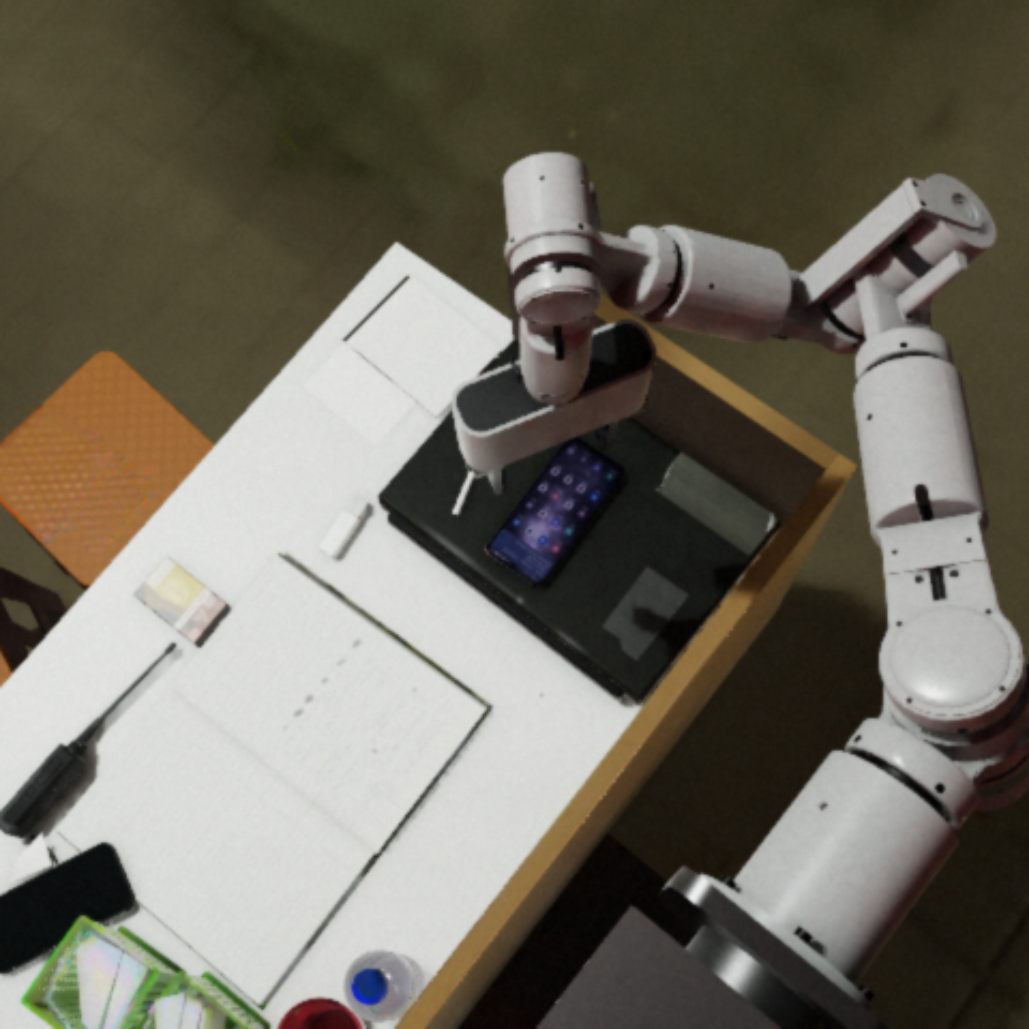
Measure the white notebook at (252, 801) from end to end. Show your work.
Real size ~ 38.6 cm
Endpoints: (158, 920), (390, 630)
Size in pixels = sqrt((390 - 158)**2 + (920 - 630)**2) = 371 px
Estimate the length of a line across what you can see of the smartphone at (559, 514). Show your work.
Real size ~ 7.5 cm
Endpoints: (527, 490), (582, 531)
Size in pixels = sqrt((582 - 527)**2 + (531 - 490)**2) = 69 px
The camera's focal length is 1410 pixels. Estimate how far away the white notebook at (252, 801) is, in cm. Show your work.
Distance = focal length * real size / size in pixels = 1410 * 38.6 / 371 = 146.7 cm
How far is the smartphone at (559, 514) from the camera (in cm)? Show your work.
Distance = focal length * real size / size in pixels = 1410 * 7.5 / 69 = 153.3 cm
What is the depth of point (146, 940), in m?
1.464
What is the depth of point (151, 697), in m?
1.545
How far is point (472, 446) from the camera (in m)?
1.105
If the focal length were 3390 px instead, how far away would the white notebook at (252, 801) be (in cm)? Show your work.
Distance = focal length * real size / size in pixels = 3390 * 38.6 / 371 = 352.7 cm
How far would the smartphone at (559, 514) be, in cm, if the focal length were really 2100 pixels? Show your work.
Distance = focal length * real size / size in pixels = 2100 * 7.5 / 69 = 228.3 cm
